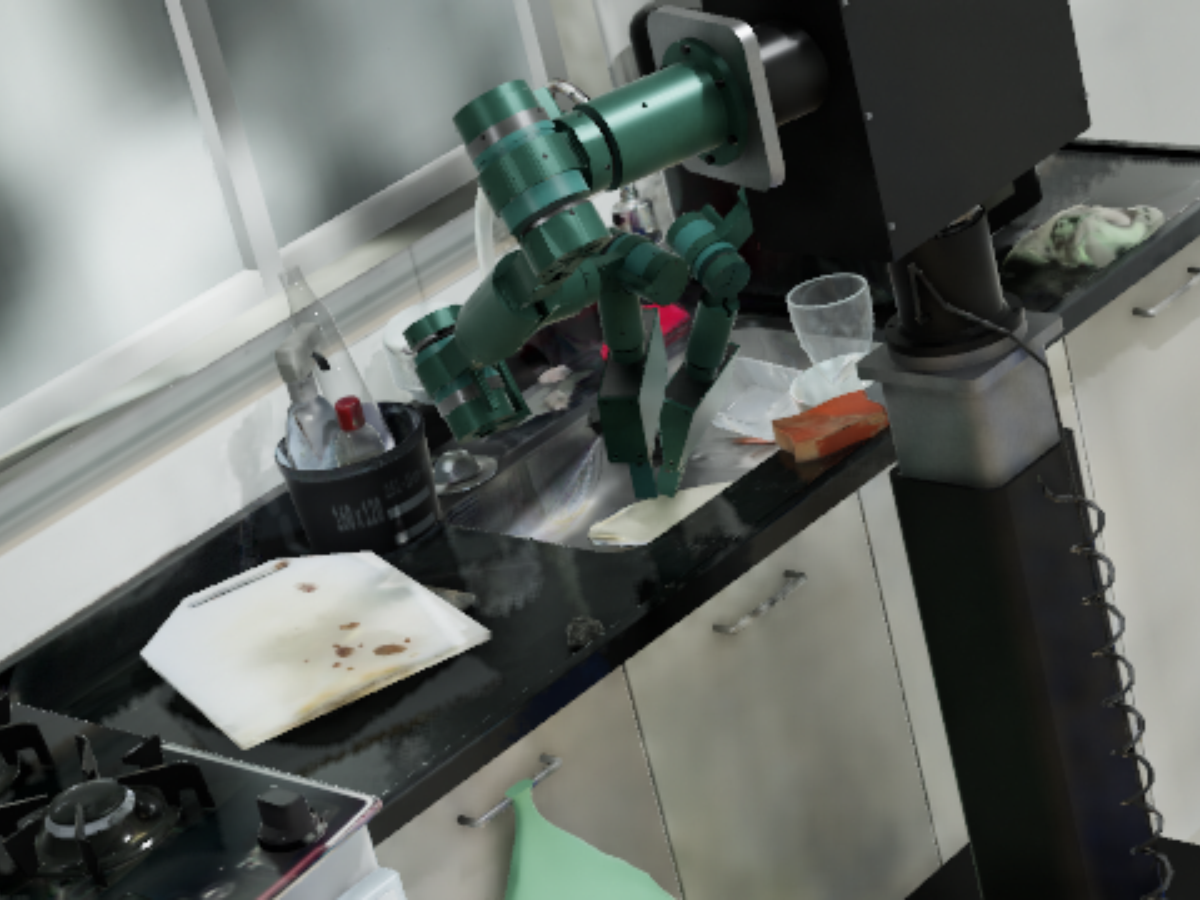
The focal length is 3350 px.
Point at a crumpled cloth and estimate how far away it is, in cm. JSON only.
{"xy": [1081, 226], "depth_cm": 385.9}
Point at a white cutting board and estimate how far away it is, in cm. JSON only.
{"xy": [296, 638], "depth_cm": 342.0}
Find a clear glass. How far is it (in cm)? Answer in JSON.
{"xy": [833, 343], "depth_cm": 377.7}
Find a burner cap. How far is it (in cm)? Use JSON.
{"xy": [98, 796], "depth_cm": 309.0}
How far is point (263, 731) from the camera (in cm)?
325.0
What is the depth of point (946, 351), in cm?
316.6
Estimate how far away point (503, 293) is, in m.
2.96
